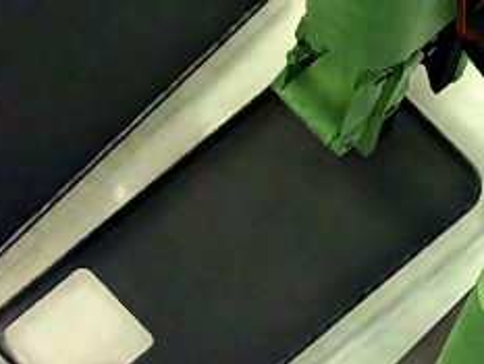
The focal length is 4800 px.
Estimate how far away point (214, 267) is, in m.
1.663
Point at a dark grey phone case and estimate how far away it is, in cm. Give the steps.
Position in the image: (264, 244)
Edge pixels: (164, 172), (309, 345)
Apparent span = √((309 − 164)² + (345 − 172)²) = 226 px
True span ≈ 8.0 cm
Depth = focal length × true span / apparent span = 4800 × 8.0 / 226 = 169.9 cm
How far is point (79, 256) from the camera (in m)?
1.664
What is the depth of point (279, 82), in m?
1.606
